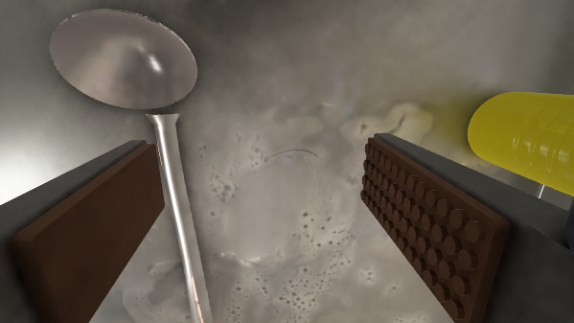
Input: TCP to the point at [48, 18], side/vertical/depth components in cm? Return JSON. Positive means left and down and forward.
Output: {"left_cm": 14.8, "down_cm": -6.0, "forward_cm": 15.7}
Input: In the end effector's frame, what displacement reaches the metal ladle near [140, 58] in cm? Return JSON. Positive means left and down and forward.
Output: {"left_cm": 8.7, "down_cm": -3.4, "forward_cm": 15.4}
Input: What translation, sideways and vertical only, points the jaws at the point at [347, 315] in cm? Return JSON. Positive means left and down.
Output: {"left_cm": -8.8, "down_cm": 20.8}
